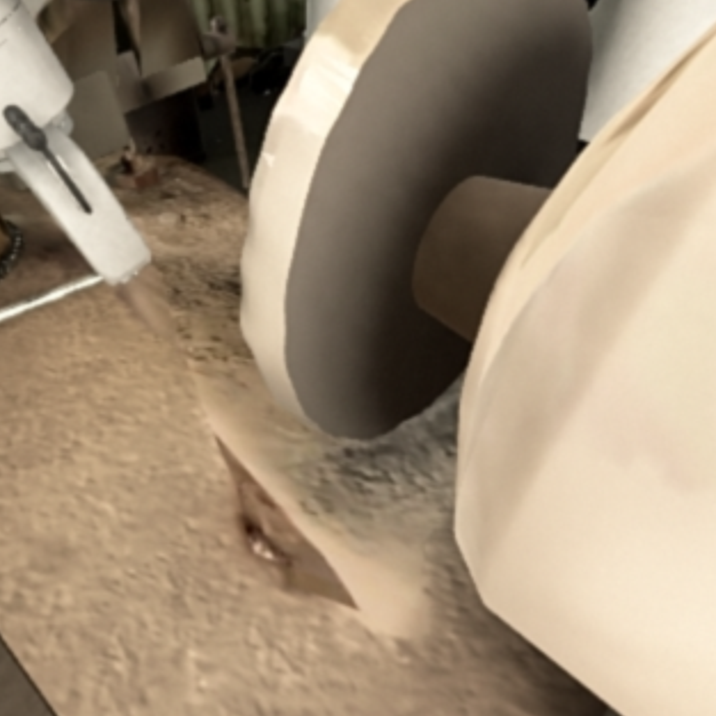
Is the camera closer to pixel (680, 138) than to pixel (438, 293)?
yes

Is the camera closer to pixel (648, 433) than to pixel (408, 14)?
yes

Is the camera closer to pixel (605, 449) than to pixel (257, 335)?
yes

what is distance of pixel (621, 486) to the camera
8.9 cm

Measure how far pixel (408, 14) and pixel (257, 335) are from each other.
9.3 cm

